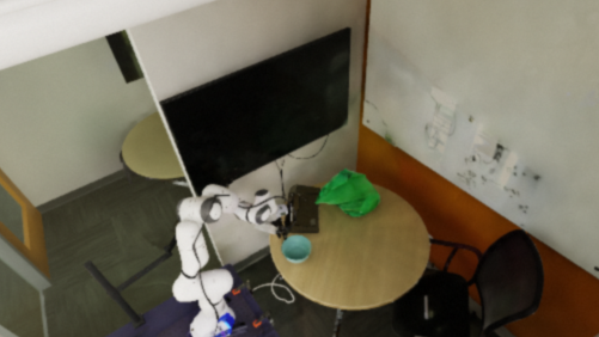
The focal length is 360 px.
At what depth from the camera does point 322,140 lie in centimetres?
253.4

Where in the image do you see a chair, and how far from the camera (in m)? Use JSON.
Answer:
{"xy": [520, 280], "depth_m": 1.673}

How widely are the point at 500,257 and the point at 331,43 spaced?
140.9 centimetres

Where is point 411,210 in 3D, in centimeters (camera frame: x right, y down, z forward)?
(67.3, 26.1, 221.1)

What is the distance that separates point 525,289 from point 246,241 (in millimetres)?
1740

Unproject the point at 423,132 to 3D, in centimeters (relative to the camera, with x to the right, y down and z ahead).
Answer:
(70.3, -20.5, 212.1)

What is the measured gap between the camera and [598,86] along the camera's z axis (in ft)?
4.398

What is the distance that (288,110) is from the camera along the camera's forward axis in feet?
6.823

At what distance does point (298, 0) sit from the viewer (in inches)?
72.67

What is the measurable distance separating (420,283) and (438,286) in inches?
3.81

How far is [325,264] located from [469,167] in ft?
3.001

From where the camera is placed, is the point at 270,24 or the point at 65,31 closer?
the point at 65,31

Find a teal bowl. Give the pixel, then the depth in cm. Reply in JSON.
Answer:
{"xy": [301, 251], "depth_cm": 202.6}

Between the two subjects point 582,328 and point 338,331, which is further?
point 338,331

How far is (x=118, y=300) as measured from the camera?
1.566 metres

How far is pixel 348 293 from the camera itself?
1.832m

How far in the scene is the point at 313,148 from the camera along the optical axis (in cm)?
253.1

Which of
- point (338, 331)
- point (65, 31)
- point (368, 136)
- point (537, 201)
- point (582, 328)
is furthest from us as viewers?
point (368, 136)

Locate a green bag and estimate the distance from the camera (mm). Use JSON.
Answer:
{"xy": [355, 196], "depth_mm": 2140}

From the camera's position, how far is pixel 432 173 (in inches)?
88.75
